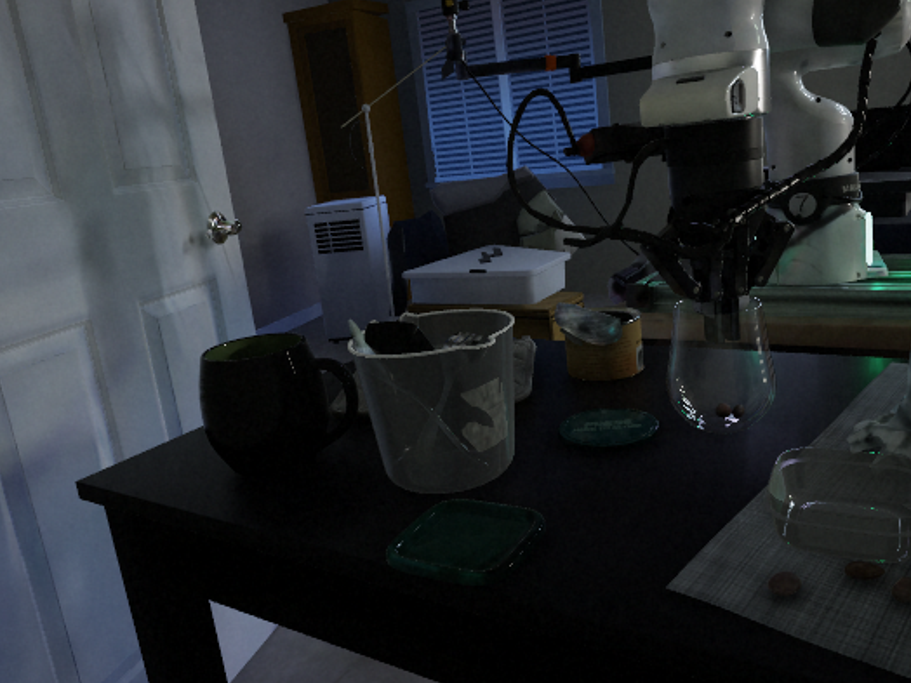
### In this image, is the open can narrower than 7in? Yes or no?
Yes.

### How wide should I open the fingers to get around the clear stemless glass at (x=722, y=395)?
3.3in.

### Which of the clear stemless glass at (x=722, y=395) and the small clear container is at the front, depth-wise?
The small clear container.

### Compare the depth of the clear measuring cup at (x=444, y=405) and the open can. Which is farther?
The open can.

